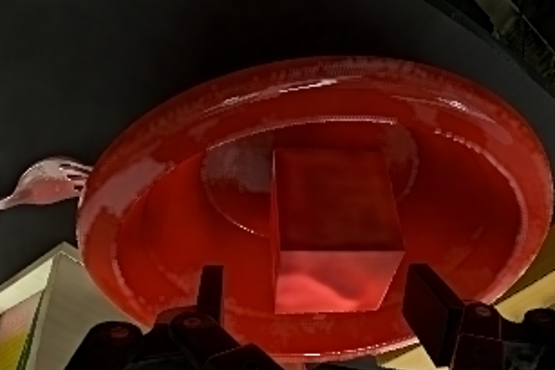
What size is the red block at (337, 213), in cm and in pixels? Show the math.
True size: about 6.7 cm
Edge pixels: (337, 150), (337, 312)
Size in pixels = 312 - 150 = 162 px
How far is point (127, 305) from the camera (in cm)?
18.4
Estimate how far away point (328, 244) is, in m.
0.160
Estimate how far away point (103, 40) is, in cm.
14.5
